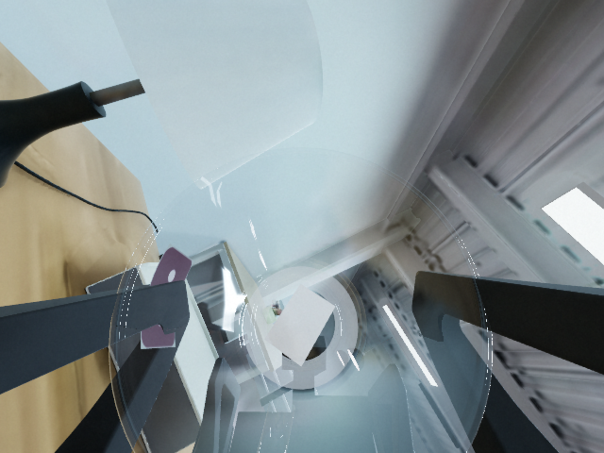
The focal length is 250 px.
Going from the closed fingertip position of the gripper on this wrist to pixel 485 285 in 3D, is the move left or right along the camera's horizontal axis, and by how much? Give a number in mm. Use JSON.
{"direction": "right", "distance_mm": 37}

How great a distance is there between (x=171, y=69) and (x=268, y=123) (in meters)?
0.093

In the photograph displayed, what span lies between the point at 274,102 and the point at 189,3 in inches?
3.60

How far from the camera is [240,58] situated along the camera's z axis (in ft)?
0.673

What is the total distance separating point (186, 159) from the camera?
222 millimetres

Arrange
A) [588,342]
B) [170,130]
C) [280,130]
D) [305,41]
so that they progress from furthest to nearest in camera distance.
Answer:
1. [280,130]
2. [305,41]
3. [170,130]
4. [588,342]

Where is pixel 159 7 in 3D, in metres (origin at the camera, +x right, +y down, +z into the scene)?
(-0.102, -0.156, 0.176)

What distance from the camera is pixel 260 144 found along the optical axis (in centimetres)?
27.1

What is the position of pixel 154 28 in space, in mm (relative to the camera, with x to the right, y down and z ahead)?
(-104, -139, 174)

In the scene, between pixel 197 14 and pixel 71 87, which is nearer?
pixel 197 14

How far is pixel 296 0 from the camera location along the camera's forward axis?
22.8 centimetres

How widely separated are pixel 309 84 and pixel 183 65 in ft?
0.384

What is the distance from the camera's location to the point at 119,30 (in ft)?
0.542

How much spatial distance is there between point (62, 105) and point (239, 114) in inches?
6.79

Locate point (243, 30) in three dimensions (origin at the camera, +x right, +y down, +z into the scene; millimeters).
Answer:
(-48, -160, 203)

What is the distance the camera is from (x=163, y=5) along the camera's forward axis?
0.177m

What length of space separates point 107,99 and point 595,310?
13.93 inches

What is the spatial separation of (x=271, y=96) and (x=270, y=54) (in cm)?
3.3

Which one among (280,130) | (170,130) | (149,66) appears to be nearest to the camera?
(149,66)

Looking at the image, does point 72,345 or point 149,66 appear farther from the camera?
point 149,66

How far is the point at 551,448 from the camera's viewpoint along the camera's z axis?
4.6cm

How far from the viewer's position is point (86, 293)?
0.315m

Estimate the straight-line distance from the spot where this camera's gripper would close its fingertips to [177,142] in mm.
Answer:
188

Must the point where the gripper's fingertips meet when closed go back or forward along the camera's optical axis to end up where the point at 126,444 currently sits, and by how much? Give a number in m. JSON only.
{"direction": "back", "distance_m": 0.027}

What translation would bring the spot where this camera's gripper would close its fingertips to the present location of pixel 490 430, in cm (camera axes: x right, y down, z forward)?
(3.7, 1.8, -3.1)

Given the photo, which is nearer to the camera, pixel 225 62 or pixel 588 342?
pixel 588 342

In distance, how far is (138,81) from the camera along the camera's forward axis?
10.10 inches
